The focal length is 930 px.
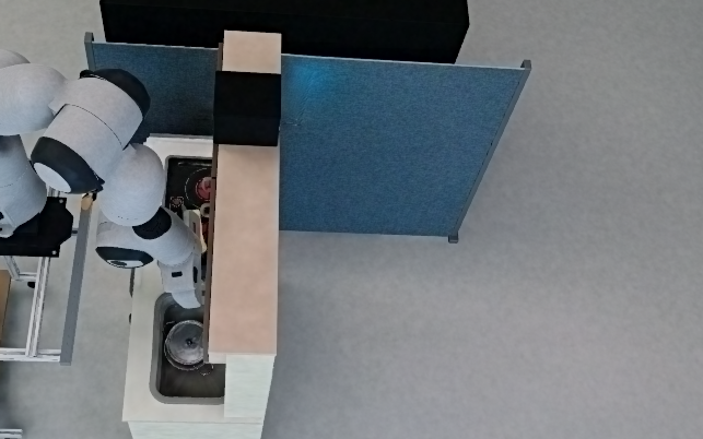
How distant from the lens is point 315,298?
8.989 feet

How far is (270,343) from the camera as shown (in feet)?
4.906

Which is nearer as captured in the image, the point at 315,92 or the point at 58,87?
the point at 58,87

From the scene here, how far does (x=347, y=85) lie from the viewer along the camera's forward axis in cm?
223.6

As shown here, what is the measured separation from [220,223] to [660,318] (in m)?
1.754

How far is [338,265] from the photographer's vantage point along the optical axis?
9.178ft

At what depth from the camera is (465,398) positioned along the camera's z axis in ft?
8.741

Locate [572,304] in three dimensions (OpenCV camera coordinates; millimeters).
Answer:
(667, 256, 2843)

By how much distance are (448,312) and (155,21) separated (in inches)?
48.85

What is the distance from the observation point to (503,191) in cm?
299.2

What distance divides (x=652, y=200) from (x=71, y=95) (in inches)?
84.88

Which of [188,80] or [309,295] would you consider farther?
[309,295]

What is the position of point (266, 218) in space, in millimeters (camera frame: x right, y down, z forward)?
(-146, -1, 1595)

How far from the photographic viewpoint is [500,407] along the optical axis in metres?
2.665

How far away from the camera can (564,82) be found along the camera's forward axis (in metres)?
3.223

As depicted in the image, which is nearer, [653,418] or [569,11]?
[653,418]

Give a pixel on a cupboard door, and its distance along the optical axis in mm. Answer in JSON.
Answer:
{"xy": [206, 345], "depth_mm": 1512}

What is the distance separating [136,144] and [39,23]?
1.796m
